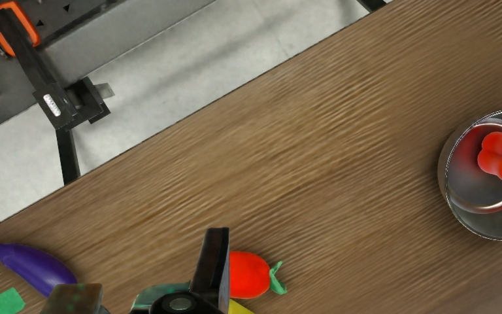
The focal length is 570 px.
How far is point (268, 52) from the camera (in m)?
1.204
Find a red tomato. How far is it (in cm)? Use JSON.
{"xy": [255, 281], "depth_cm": 49.7}
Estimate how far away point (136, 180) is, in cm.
52.0
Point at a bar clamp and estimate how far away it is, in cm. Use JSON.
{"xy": [73, 108], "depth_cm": 45.4}
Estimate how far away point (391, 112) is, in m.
0.526
